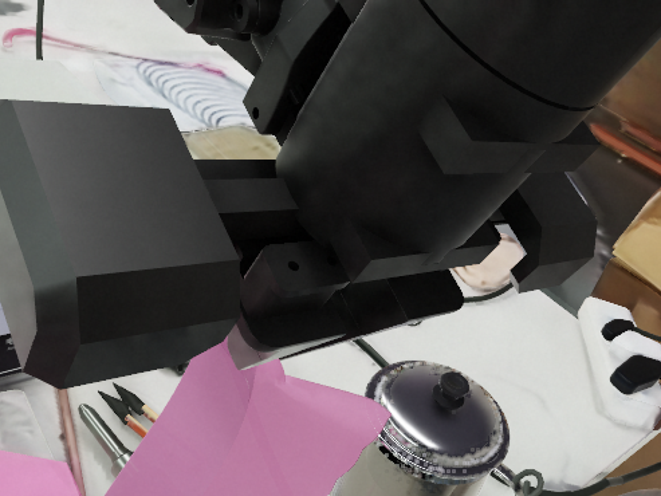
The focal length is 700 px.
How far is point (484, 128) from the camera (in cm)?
14.6
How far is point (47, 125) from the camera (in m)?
0.143
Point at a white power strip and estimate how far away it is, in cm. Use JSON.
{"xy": [636, 372], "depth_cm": 72.1}
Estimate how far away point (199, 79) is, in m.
1.074
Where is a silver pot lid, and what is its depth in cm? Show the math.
Location: (439, 417)
Opposite edges: (367, 384), (506, 454)
Span in pixels = √((506 - 367)² + (454 - 384)²) = 156 px
Physical span ≈ 10.6 cm
Distance = focal length · physical span / span in pixels = 700 · 10.6 / 156 = 47.6 cm
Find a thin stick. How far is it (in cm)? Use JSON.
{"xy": [67, 425], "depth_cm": 48.8}
